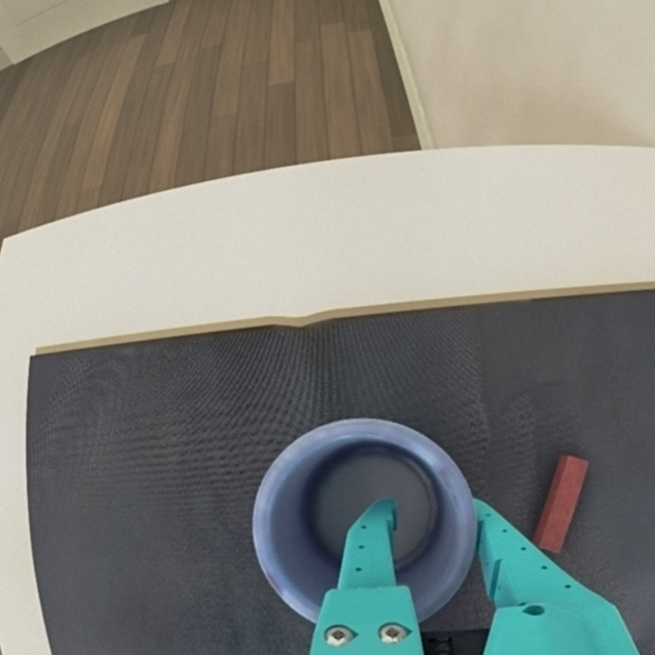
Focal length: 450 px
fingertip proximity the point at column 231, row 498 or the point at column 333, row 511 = point at column 333, row 511
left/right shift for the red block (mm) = right 69
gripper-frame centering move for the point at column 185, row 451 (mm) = left 110, down 12
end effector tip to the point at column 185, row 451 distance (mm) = 122
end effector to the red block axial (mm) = 30
